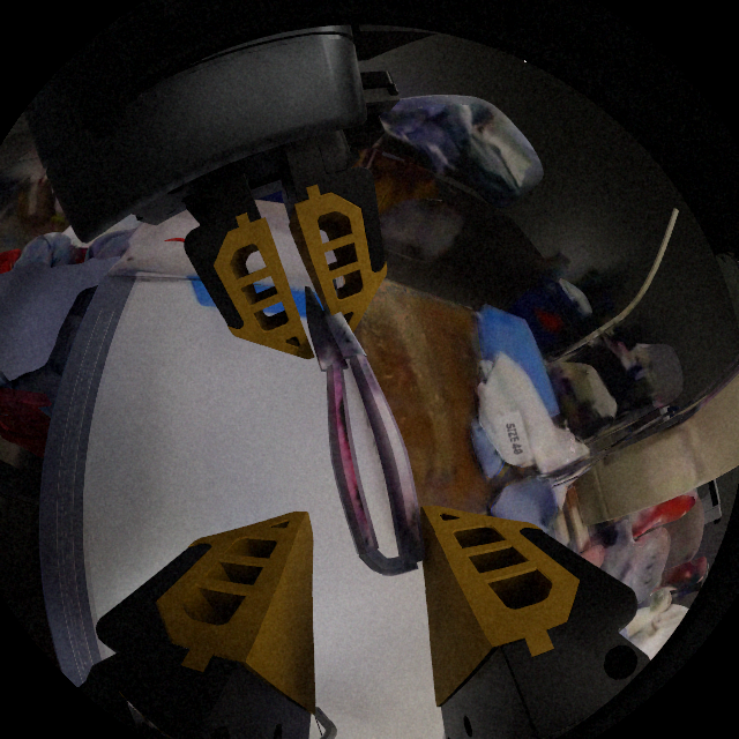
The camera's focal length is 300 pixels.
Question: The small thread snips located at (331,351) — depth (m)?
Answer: 0.106 m.

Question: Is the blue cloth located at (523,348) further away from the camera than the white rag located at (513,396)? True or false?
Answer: True.

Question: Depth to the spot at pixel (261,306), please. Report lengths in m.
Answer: 0.096 m.

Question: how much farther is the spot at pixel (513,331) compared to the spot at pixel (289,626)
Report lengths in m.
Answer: 0.632 m.

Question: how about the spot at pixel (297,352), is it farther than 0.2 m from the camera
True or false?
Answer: False.

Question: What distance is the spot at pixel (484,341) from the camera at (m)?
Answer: 0.622 m.

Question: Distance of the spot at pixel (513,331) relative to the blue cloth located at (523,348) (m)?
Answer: 0.051 m.

